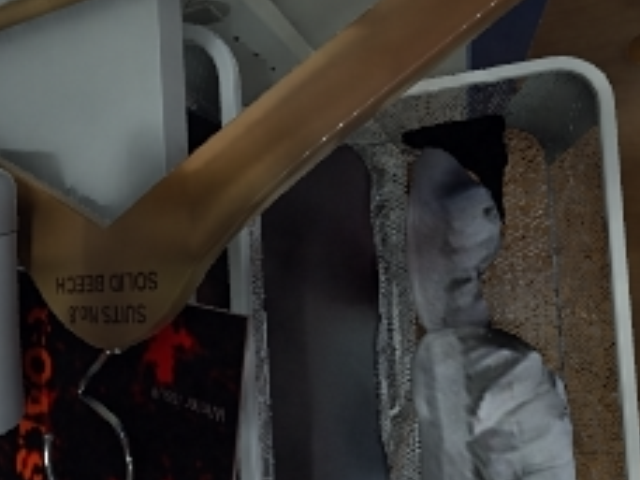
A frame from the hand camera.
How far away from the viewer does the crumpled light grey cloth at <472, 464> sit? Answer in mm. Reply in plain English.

I'd estimate 429mm.

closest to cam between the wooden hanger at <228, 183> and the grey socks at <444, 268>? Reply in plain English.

The wooden hanger is closest.

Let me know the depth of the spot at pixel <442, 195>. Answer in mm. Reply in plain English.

450mm from the camera.

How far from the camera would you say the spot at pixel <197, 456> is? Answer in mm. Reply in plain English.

Around 173mm.

